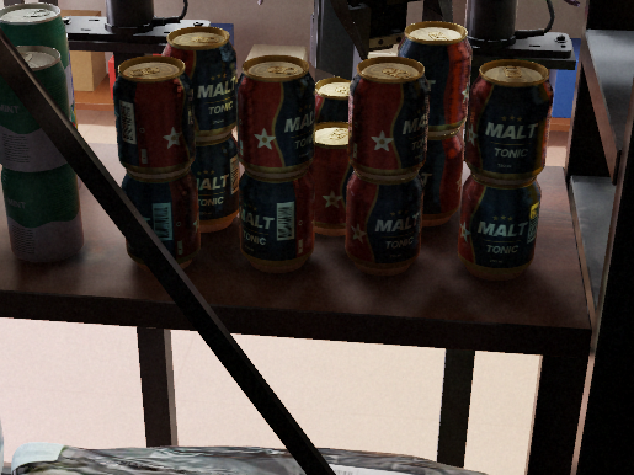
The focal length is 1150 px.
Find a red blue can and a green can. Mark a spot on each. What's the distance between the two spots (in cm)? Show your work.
Red blue can: at (384, 209), depth ~ 94.3 cm
Green can: at (27, 208), depth ~ 98.0 cm
Offset in the image plane ~ 30.2 cm
Depth offset = 98.0 - 94.3 = 3.7 cm
Total distance = sqrt(offset in the image plane**2 + depth offset**2) = sqrt(30.2**2 + 3.7**2) = 30.4 cm
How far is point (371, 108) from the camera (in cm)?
90.2
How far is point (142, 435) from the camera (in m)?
2.427
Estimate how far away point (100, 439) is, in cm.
241.5
